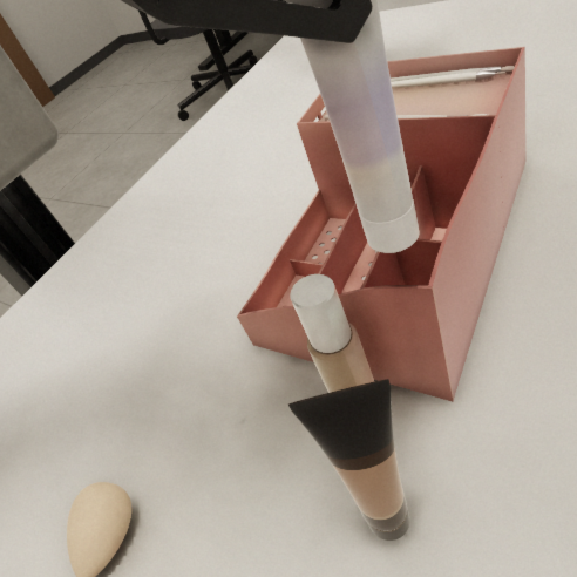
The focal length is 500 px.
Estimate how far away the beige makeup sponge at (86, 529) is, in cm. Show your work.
Real size ~ 3.7 cm
Edge pixels: (66, 523), (121, 541)
Size in pixels = sqrt((121 - 66)**2 + (541 - 523)**2) = 58 px
Distance from the camera = focal length * real size / size in pixels = 500 * 3.7 / 58 = 31.9 cm
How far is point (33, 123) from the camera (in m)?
0.621
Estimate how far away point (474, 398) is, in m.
0.317
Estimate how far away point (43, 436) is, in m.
0.420
